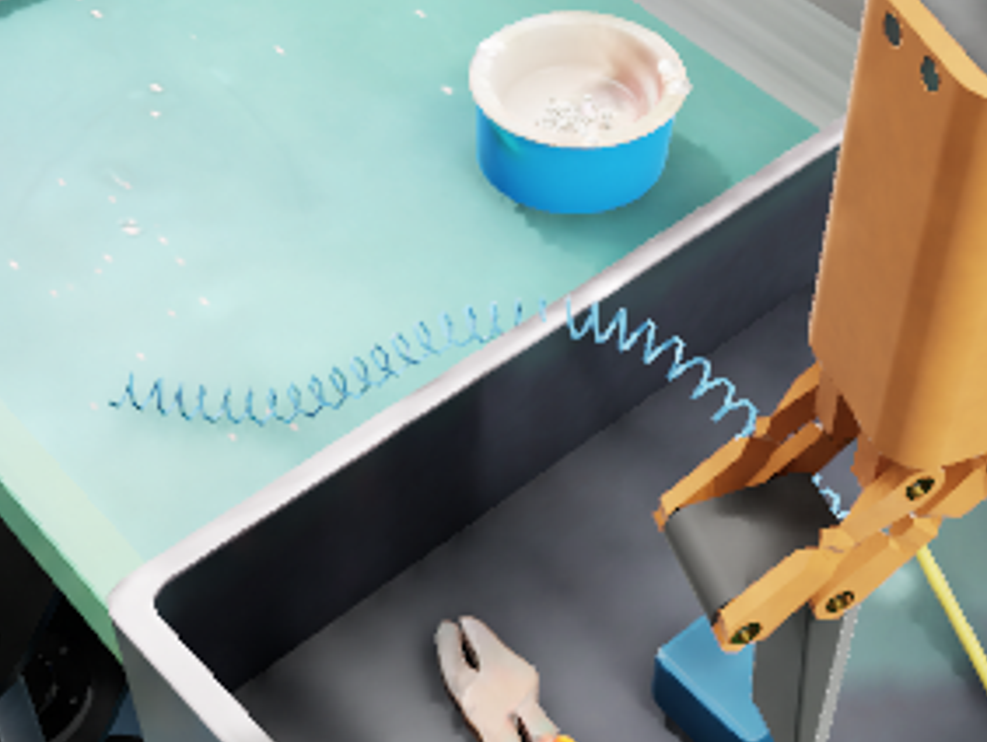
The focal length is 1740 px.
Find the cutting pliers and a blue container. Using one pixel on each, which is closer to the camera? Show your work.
Cutting pliers: pixel (498, 705), depth: about 53.4 cm
Blue container: pixel (600, 75), depth: about 74.8 cm
Compare the depths: 53.4 < 74.8
Closer: cutting pliers
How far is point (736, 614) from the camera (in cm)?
31.1
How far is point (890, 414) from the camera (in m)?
0.289
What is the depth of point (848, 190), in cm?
28.3
